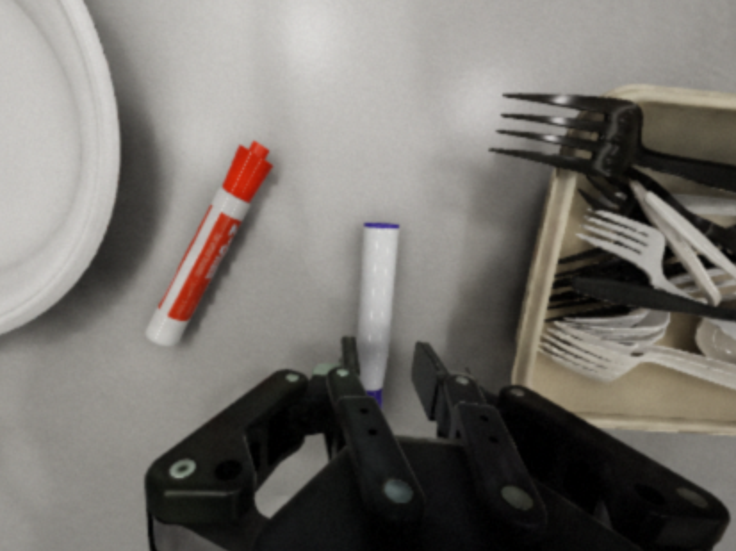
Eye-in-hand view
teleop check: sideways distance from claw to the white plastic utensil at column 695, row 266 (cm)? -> I'd say 16.7cm right.
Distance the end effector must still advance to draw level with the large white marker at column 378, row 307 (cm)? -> Approx. 1.4cm.
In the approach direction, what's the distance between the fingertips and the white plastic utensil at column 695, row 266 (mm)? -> 13mm from the fingertips.
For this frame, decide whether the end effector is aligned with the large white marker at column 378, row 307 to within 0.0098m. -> No
